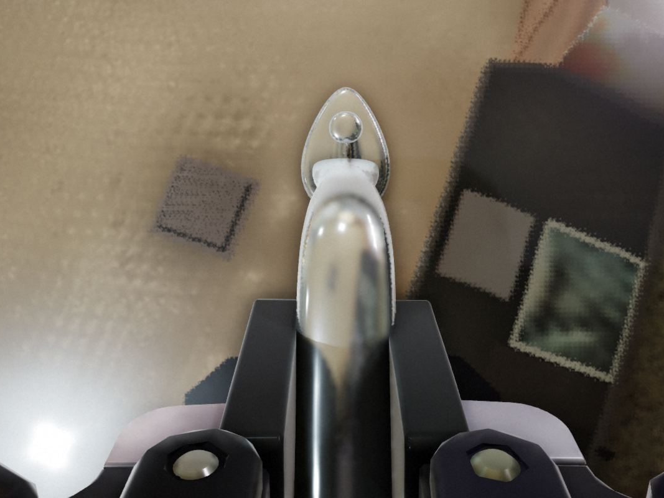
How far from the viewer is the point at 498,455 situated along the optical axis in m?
0.060

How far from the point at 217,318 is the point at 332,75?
5.2 cm

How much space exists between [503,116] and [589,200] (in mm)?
23

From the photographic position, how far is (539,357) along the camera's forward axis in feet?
0.401

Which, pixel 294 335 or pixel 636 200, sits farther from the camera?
pixel 636 200

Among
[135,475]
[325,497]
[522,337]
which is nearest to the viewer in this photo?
[135,475]

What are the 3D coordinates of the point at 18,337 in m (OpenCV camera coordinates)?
(-0.059, 0.017, 0.126)

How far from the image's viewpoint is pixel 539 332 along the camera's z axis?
0.402 feet

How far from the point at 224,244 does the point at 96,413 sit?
39mm

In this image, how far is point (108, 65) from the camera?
0.132 meters

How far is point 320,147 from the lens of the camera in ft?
0.409

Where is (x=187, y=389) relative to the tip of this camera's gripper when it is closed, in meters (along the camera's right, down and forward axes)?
(-0.029, 0.008, 0.016)

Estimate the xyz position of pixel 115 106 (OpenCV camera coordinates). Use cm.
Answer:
(-4.2, -2.8, 13.0)

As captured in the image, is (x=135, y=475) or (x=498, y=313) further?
(x=498, y=313)

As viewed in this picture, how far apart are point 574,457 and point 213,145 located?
0.087 meters

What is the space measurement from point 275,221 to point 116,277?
32mm

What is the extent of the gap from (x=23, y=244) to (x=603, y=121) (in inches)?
4.53

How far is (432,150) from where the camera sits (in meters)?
0.126

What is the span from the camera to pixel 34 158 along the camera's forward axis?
131 millimetres

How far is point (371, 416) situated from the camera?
89 mm

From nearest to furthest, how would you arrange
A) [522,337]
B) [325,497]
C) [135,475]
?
1. [135,475]
2. [325,497]
3. [522,337]

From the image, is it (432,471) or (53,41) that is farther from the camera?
(53,41)

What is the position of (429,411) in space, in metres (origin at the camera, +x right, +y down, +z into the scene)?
(0.011, 0.018, 0.073)

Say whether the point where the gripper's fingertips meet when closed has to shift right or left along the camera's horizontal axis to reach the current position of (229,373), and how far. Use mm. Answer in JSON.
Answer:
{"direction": "left", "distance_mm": 21}

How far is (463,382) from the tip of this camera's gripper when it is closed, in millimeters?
27

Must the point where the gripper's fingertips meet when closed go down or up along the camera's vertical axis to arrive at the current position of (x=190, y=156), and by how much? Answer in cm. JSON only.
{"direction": "up", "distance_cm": 3.5}

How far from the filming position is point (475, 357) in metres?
0.122
